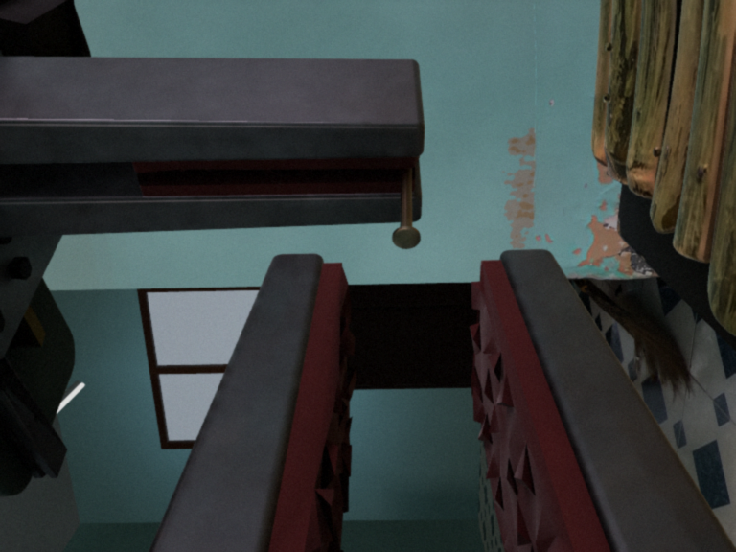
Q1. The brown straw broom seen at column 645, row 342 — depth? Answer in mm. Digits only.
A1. 1640

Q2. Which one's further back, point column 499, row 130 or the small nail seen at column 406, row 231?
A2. point column 499, row 130

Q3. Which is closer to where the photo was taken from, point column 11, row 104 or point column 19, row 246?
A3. point column 11, row 104

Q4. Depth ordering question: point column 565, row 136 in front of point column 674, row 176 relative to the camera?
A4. no

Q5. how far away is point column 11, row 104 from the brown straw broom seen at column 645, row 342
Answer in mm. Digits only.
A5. 1717

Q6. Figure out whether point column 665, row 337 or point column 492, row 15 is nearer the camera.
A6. point column 492, row 15

